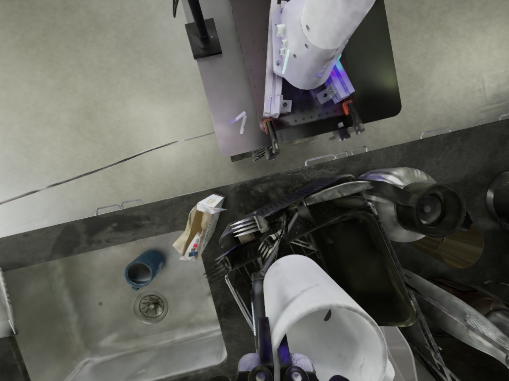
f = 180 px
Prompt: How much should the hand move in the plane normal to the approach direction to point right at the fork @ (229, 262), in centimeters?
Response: It's 5.5 centimeters left and 3.0 centimeters down in the gripper's frame.

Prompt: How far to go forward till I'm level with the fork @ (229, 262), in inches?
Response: Around 7.1 inches to go.

